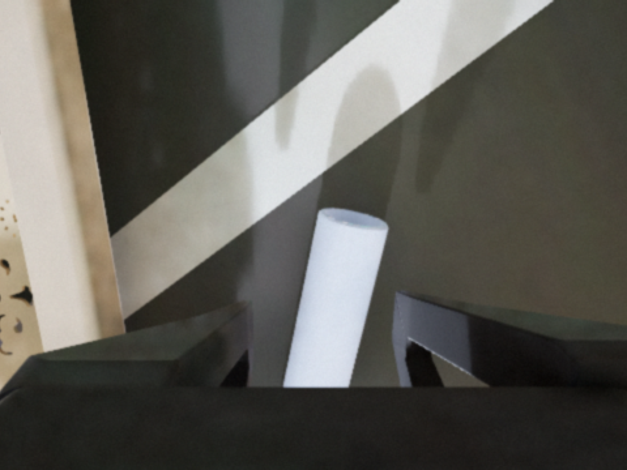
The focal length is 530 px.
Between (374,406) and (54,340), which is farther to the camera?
(54,340)

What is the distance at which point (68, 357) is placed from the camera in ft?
0.198

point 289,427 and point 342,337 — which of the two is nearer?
point 289,427

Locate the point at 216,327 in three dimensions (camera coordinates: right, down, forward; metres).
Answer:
(-0.016, 0.015, 0.085)

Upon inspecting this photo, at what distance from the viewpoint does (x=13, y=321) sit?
0.168 metres

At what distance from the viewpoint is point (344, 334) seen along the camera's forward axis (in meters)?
0.139

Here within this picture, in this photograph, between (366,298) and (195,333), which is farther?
(366,298)

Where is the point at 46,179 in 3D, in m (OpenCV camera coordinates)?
(-0.054, -0.011, 0.105)

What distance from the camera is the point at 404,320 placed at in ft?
0.403

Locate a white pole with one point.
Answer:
(352, 252)

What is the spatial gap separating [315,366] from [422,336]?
4.2 cm

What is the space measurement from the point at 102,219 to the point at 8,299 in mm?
78

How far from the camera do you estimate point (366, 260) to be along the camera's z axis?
13.4 cm

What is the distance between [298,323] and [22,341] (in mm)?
95

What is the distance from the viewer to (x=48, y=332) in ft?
0.371

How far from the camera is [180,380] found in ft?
0.199

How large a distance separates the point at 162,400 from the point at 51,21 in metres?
0.084

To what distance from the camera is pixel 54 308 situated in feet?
0.366
